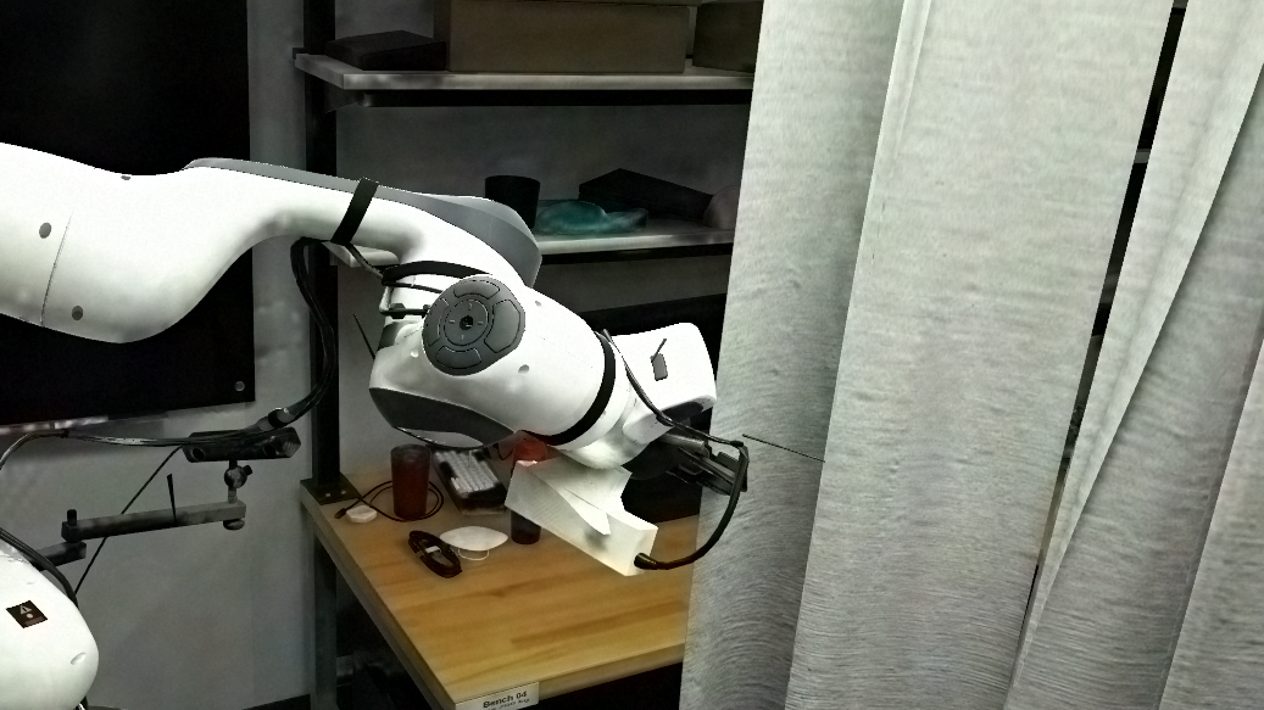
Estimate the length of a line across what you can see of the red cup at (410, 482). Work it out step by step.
Real size ~ 16.1 cm
Edge pixels: (410, 444), (410, 518)
Apparent size = 518 - 444 = 74 px
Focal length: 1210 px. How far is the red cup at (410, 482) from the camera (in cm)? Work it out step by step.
Depth = focal length * real size / apparent size = 1210 * 16.1 / 74 = 263.3 cm
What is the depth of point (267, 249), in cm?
257.7
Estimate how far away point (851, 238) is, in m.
1.011
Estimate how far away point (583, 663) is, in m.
2.164
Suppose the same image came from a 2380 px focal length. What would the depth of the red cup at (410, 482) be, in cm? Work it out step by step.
Depth = focal length * real size / apparent size = 2380 * 16.1 / 74 = 517.8 cm
